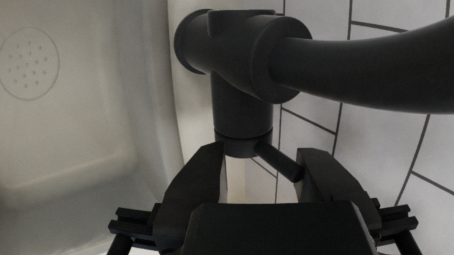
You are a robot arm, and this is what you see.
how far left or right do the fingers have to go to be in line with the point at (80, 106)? 0.131 m left
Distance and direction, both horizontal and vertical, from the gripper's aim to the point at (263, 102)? 0.000 m right; 0.026 m up
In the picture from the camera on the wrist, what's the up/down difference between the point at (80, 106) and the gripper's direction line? 0.007 m up
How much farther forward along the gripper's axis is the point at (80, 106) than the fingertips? 0.050 m
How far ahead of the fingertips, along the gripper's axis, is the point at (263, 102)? 0.007 m
